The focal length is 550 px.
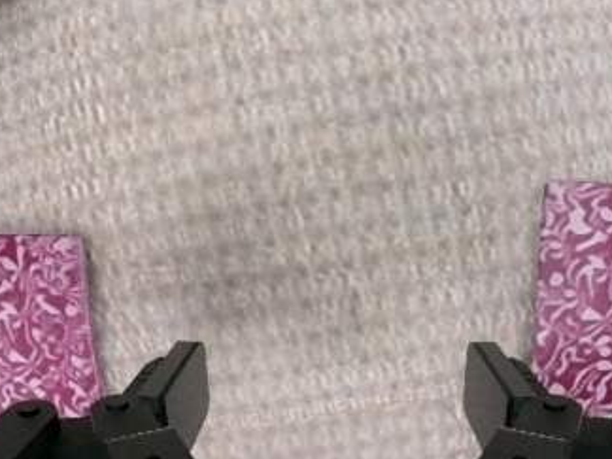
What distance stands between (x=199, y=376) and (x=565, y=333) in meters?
0.120

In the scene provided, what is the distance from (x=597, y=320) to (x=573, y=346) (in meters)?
0.013

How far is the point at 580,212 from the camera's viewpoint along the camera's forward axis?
16.6 cm

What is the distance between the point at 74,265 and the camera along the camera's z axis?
0.177 metres

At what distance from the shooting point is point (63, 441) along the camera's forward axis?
98mm

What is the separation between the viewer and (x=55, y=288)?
0.589 feet

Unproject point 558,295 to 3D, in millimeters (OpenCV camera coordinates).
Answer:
(84, 22, 170)

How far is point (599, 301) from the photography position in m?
0.170

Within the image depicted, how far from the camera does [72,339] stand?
0.597 feet

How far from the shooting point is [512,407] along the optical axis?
107 millimetres

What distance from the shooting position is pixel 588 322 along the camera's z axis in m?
0.171

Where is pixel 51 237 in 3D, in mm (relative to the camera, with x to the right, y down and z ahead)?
(-87, 2, 176)

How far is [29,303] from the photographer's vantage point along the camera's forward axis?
0.596 feet

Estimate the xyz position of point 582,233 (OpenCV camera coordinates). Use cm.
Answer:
(9.1, 0.1, 16.7)
